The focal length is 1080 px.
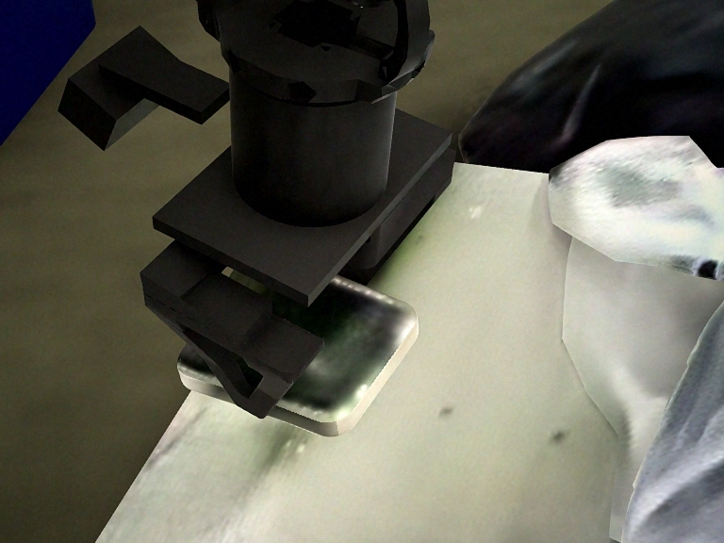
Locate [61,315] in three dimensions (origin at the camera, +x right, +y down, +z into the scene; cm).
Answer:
(-52.0, 7.6, 186.2)

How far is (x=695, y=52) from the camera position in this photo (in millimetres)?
1032

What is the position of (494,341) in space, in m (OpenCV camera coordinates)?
(0.077, 0.041, 0.626)

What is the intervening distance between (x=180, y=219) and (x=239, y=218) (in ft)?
0.068

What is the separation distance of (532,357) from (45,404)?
125.2 centimetres

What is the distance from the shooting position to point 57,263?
1.974 metres

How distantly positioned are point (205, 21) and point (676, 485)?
248 millimetres

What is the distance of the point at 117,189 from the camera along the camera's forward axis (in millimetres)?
2132

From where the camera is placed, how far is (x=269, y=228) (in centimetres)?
37.5

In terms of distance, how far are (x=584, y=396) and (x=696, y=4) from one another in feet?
2.377

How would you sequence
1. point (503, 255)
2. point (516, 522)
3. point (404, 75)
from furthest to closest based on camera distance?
point (503, 255) → point (516, 522) → point (404, 75)

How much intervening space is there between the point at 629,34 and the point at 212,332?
0.885m

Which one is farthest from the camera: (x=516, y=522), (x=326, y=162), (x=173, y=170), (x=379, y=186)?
(x=173, y=170)

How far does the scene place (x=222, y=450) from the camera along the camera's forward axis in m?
0.587

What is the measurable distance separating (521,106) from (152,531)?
0.663 meters

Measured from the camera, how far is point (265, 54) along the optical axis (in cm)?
33.4

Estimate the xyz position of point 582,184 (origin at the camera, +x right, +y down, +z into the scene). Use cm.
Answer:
(14.1, -5.6, 68.8)

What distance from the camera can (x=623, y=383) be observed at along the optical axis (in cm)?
58.4

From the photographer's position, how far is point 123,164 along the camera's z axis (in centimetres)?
219.9

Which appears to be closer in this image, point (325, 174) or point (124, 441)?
point (325, 174)

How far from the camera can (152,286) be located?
1.252 feet

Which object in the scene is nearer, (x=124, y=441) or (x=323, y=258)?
(x=323, y=258)

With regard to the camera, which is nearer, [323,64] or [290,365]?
[323,64]
